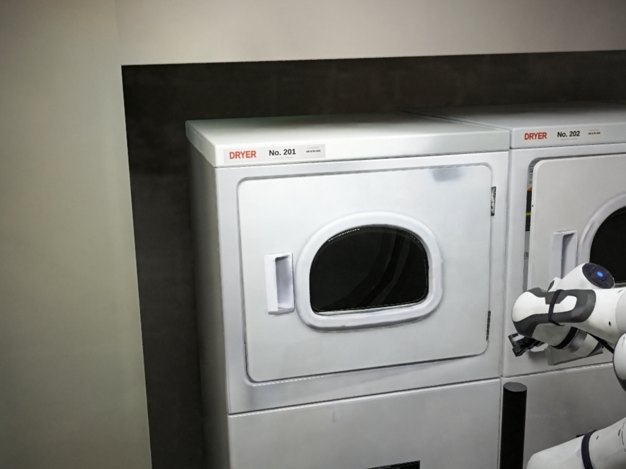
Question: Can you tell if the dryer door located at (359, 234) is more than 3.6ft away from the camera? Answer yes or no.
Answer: yes

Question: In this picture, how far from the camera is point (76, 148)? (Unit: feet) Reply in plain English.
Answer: 4.9ft.

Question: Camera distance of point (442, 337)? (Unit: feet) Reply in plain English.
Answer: I'd estimate 5.9ft.

